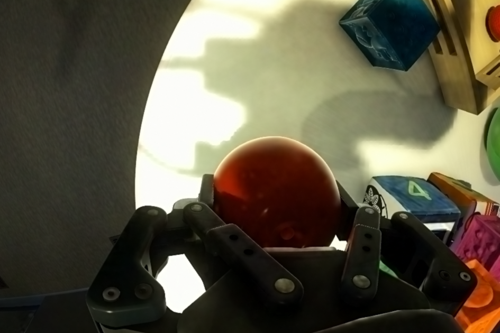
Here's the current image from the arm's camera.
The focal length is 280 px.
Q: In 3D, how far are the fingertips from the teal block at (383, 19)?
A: 148 millimetres
